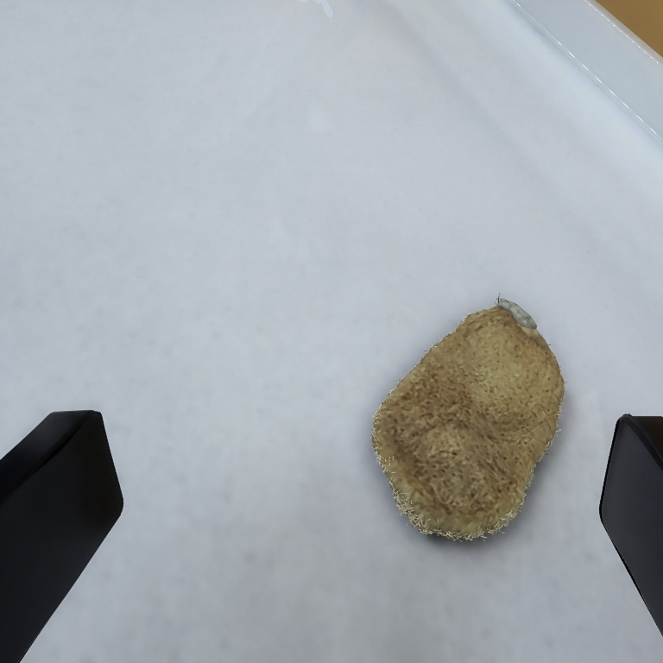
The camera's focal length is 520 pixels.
1. Sideways adjustment for the surface at (x=334, y=257)?
left: 1.0 inches
2. Closer to the TCP: the surface at (x=271, y=104) or the surface at (x=186, y=11)?
the surface at (x=271, y=104)
3. How far must the jaws travel forward to reach the level of the surface at (x=334, y=257)?
8.2 inches
